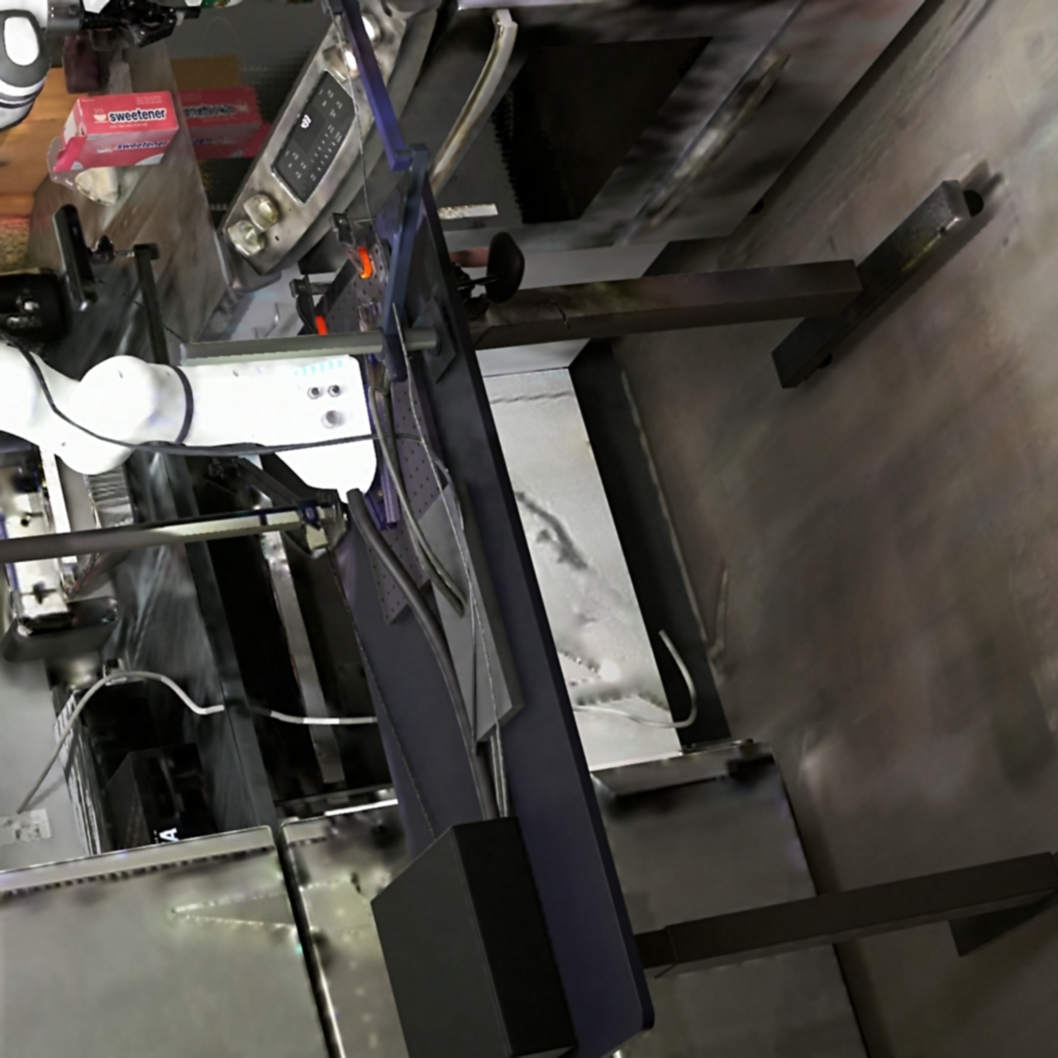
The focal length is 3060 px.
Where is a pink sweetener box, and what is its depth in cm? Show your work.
Position in the image: (154, 126)
Opposite edges: (61, 134), (178, 125)
Apparent size = sqrt((178 - 61)**2 + (134 - 125)**2) = 117 px
Physical size ~ 19.4 cm
Depth = focal length * physical size / apparent size = 3060 * 19.4 / 117 = 507.4 cm
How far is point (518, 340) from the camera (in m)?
4.410
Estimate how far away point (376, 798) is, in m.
5.058
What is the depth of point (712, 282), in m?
4.496
